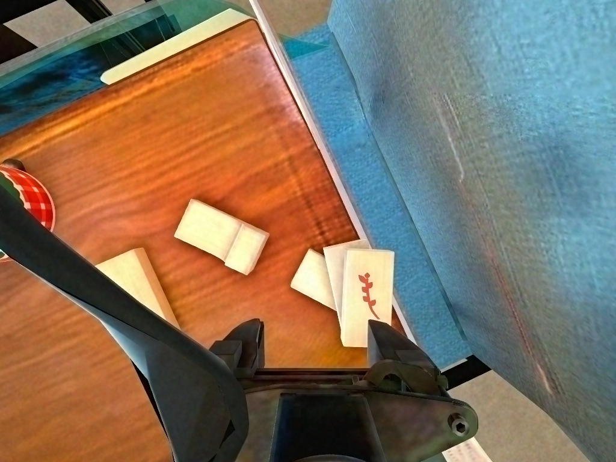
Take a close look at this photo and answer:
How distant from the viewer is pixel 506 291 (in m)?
0.35

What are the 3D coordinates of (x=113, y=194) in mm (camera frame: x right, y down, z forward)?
(-144, -27, 244)

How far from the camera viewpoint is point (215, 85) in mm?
243

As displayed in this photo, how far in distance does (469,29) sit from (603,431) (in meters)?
0.35

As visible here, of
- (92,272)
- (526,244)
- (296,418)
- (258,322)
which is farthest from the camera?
(526,244)

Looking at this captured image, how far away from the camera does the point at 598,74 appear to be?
19.8 centimetres

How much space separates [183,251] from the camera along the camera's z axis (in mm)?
246

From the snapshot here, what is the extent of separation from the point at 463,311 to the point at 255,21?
0.44 metres

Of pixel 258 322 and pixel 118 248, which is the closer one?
pixel 258 322

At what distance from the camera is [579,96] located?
213mm

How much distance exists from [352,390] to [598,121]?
0.23 meters

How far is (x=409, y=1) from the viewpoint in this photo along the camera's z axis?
12.36 inches

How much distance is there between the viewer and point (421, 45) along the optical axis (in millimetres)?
320

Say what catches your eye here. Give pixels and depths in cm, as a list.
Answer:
- rectangular block (370,281): 20.4 cm
- wooden block (234,237): 22.8 cm

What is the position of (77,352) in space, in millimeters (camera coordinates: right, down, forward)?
(-173, 91, 247)

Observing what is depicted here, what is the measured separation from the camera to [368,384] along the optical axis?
0.11 m

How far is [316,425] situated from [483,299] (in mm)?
382

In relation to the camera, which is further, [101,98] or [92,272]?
[101,98]
